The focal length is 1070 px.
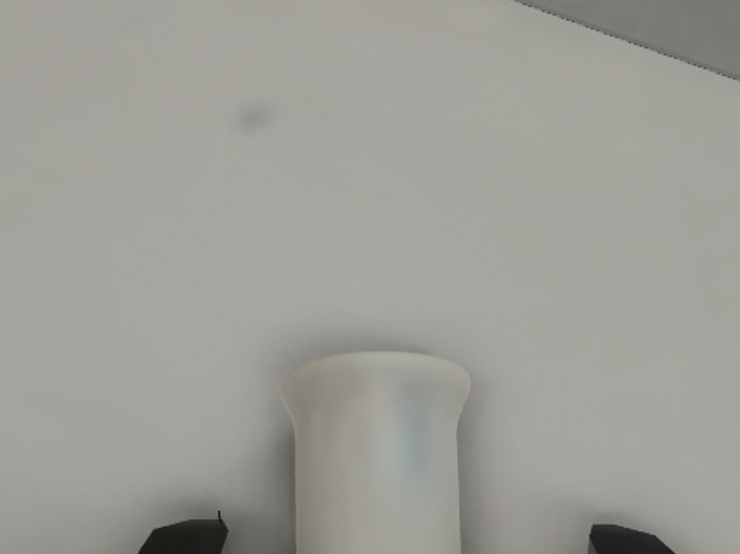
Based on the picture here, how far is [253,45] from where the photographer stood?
20.8 cm

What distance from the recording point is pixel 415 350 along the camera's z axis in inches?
7.26

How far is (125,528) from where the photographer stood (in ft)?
0.561

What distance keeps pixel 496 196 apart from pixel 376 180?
2.2 centimetres

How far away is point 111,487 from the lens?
0.174 metres

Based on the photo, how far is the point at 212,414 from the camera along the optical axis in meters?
0.179

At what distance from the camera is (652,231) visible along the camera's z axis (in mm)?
194

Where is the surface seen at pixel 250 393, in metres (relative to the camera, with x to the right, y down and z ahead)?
(-0.021, 0.020, 0.181)

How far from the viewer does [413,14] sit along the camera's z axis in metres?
0.212

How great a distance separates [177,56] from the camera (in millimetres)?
207

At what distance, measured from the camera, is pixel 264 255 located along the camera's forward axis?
0.627 ft

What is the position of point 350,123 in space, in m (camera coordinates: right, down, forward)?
(-0.004, -0.028, 0.202)

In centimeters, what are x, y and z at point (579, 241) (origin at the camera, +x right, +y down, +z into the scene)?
(3.7, -0.6, 19.3)
